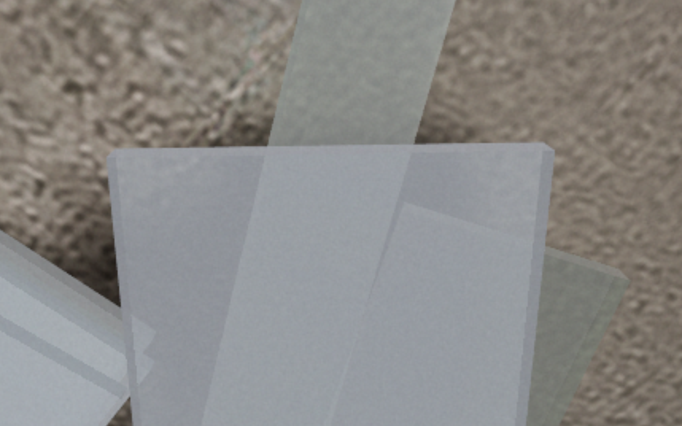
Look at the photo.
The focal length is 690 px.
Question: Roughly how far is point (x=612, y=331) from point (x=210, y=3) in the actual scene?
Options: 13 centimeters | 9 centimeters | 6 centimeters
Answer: 9 centimeters

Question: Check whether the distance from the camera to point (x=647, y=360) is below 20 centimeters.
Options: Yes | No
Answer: Yes

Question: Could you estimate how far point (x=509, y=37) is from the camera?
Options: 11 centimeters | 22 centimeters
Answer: 11 centimeters

